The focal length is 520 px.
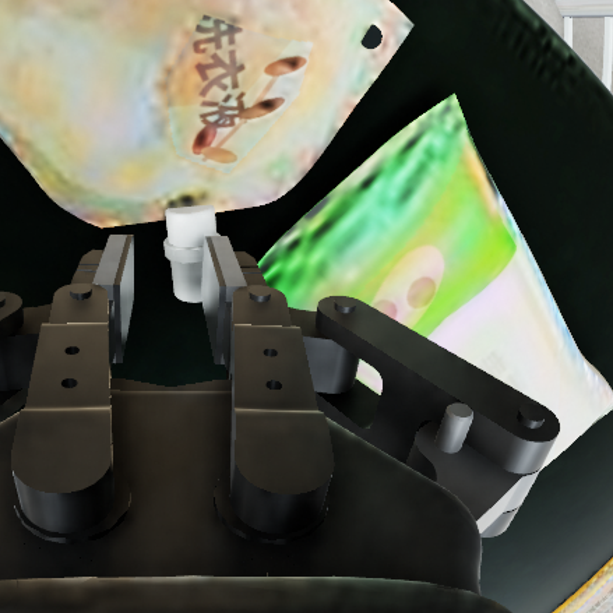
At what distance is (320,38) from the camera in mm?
132

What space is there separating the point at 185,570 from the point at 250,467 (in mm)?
14

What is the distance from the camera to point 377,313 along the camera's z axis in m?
0.114

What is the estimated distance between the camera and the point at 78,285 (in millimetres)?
104

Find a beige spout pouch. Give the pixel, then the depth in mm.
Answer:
(205, 64), 121 mm

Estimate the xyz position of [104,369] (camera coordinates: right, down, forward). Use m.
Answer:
(-0.030, 0.010, 0.075)

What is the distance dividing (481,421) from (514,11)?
15.0 cm

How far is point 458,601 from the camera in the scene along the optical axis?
32 mm

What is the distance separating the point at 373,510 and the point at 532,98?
0.553 ft

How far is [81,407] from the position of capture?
0.216 feet

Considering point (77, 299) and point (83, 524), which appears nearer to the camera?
point (83, 524)

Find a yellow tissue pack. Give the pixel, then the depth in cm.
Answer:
[601,602], 38.6 cm

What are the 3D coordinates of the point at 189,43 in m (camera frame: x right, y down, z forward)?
(-0.028, -0.067, 0.117)

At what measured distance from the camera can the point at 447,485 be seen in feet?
0.262

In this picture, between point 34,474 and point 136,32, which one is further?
point 136,32

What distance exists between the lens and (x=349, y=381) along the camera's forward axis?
0.119 metres

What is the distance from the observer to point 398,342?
4.07 inches

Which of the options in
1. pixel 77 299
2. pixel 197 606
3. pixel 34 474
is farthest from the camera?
pixel 77 299
